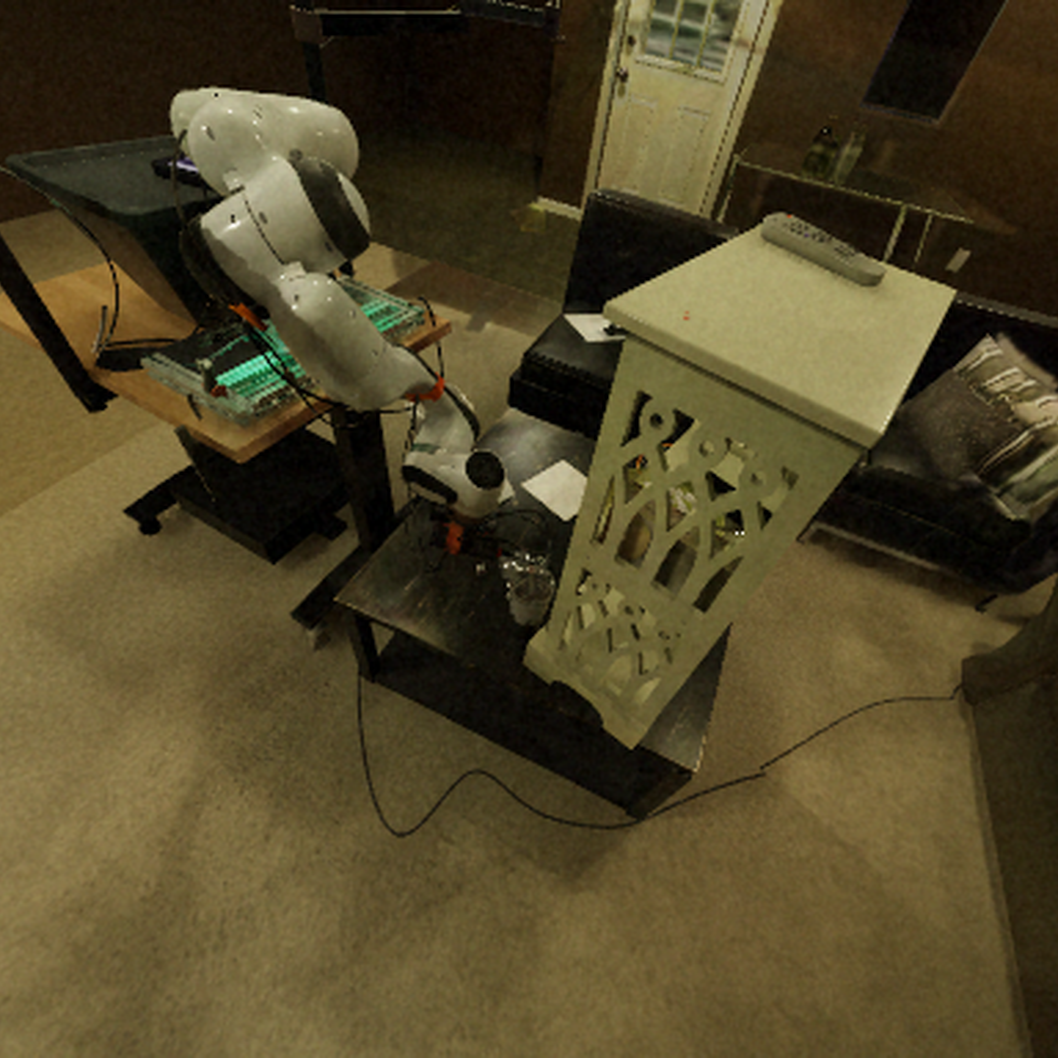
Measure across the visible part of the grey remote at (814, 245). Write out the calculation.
Real span ≈ 15.9 cm
Edge pixels: (763, 220), (881, 279)
Span in pixels = √((881 - 763)² + (279 - 220)²) = 132 px
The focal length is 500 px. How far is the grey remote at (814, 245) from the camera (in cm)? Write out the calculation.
Depth = focal length × real span / span in pixels = 500 × 15.9 / 132 = 60.2 cm
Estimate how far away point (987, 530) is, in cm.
159.5
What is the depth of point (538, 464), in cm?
141.2
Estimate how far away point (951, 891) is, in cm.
120.5
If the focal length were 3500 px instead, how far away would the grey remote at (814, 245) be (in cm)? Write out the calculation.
Depth = focal length × real span / span in pixels = 3500 × 15.9 / 132 = 421.6 cm
